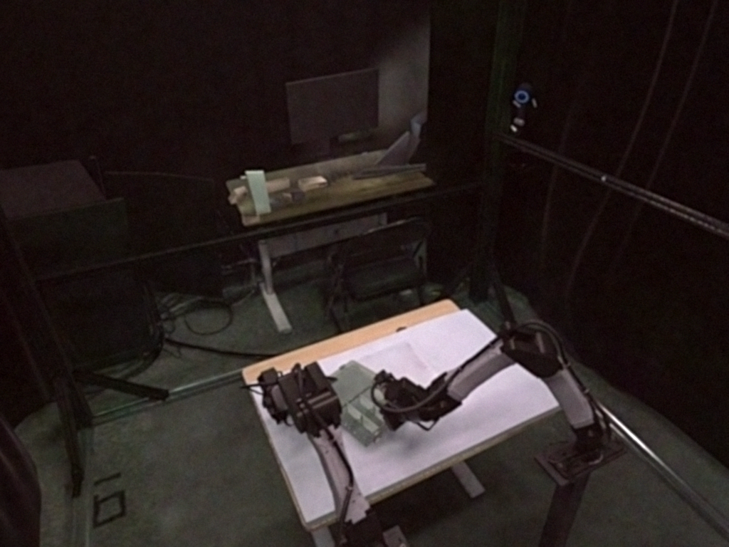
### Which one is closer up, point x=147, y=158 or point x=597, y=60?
Point x=597, y=60.

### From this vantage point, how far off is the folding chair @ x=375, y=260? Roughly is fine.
Approximately 8ft.

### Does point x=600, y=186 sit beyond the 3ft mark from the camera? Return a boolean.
True

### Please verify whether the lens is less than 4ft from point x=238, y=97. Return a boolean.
False

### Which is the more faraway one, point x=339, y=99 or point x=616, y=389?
Point x=339, y=99.

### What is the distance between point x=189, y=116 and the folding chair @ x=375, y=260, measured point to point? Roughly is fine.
Approximately 4ft.

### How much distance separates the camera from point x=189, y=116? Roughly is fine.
Approximately 9ft.

